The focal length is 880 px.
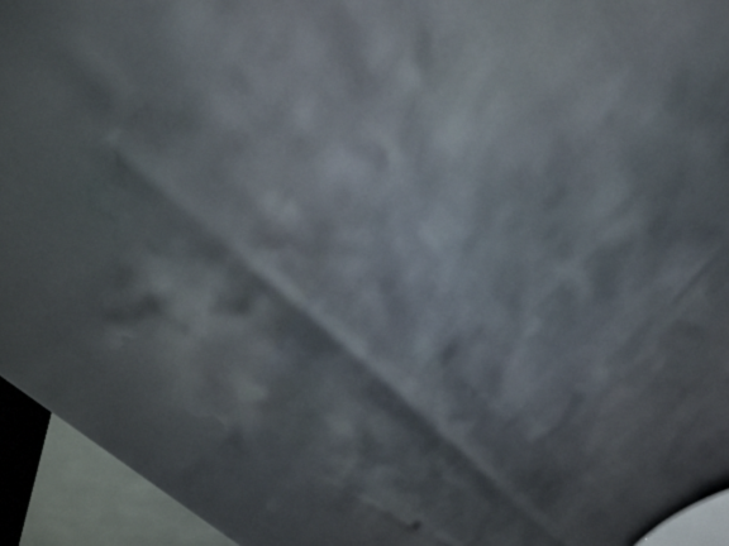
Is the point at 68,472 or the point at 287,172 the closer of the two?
the point at 287,172

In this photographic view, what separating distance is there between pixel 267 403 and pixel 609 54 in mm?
135

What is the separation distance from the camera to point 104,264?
22.7 centimetres

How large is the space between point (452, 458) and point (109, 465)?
3.410 feet

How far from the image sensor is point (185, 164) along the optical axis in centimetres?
21.7

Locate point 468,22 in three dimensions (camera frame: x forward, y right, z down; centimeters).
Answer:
(21.0, 2.5, -6.0)

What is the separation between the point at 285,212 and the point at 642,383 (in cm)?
12.9

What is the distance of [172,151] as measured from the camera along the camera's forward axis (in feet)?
0.706

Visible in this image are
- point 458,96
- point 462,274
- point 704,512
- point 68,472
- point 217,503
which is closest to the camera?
point 458,96

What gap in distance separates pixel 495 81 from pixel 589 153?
0.034 m

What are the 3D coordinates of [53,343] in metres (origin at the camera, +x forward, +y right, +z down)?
(0.236, -0.082, 0.019)

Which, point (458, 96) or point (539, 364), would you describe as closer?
point (458, 96)

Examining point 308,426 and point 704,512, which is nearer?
point 308,426

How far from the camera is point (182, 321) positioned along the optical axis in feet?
0.784

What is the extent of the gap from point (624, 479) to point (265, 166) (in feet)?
0.547

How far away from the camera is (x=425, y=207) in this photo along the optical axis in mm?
233

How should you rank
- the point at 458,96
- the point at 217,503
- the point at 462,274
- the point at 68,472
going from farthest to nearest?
the point at 68,472
the point at 217,503
the point at 462,274
the point at 458,96

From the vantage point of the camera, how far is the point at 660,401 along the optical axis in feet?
0.919

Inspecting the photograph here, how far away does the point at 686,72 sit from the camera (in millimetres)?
225

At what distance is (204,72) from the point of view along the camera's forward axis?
0.679 ft

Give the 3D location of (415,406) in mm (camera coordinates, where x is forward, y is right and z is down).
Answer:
(266, 16, 40)

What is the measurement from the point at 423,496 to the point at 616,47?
152 millimetres

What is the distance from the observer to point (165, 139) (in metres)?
0.214
